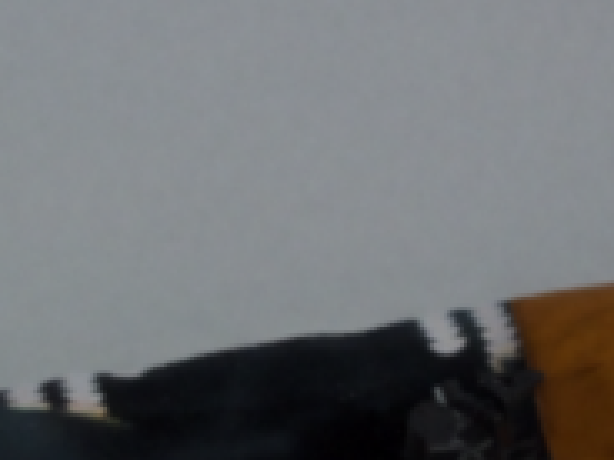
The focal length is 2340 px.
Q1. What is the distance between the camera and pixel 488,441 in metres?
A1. 2.74

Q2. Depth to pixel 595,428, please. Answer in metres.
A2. 2.72

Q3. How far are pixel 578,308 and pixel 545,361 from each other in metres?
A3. 0.09

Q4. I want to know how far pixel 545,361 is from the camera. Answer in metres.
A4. 2.86

